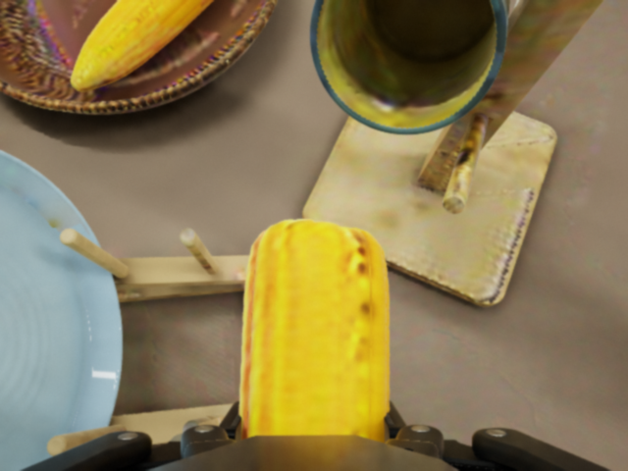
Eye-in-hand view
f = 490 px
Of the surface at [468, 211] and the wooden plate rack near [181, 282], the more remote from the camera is the surface at [468, 211].
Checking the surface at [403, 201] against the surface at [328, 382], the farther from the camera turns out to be the surface at [403, 201].
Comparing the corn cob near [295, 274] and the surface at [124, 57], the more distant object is the surface at [124, 57].
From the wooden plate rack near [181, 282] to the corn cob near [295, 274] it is 19.2 cm.
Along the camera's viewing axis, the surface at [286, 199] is 39.1 cm out.
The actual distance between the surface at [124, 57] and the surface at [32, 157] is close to 11.1 cm.
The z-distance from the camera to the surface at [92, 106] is 36.7 cm.
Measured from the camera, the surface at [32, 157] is 39.9 cm away.
